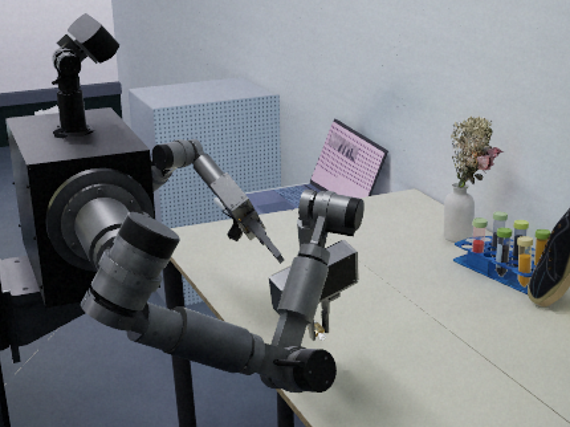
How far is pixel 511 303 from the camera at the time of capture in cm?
193.0

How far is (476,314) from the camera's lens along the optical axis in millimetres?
1881

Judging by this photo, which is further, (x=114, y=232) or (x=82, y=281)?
(x=82, y=281)

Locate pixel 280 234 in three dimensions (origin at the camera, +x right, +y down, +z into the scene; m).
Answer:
(-0.012, 0.054, 2.328)

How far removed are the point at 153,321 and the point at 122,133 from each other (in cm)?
39.2

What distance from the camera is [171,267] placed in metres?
2.329

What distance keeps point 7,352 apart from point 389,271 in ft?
5.846

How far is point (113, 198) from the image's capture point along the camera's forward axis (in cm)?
130.6

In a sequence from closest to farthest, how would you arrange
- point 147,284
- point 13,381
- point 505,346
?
1. point 147,284
2. point 505,346
3. point 13,381

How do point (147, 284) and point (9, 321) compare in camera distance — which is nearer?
point (147, 284)

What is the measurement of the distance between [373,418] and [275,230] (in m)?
0.901

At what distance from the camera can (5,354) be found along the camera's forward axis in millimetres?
3282

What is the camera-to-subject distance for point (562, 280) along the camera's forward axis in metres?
1.859

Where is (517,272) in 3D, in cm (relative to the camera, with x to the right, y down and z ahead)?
(51.5, 13.0, 196.6)

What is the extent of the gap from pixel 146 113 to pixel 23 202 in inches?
78.03

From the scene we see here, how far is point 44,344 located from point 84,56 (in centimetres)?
211.8

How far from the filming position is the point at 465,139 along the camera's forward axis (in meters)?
2.127

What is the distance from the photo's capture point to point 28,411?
2925 millimetres

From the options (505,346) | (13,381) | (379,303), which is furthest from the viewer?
(13,381)

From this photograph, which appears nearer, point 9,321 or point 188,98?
point 9,321

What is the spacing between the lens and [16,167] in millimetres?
1484

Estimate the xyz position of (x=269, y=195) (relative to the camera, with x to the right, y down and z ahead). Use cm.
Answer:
(-5.0, -5.9, 297.3)

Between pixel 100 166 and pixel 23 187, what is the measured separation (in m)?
0.165
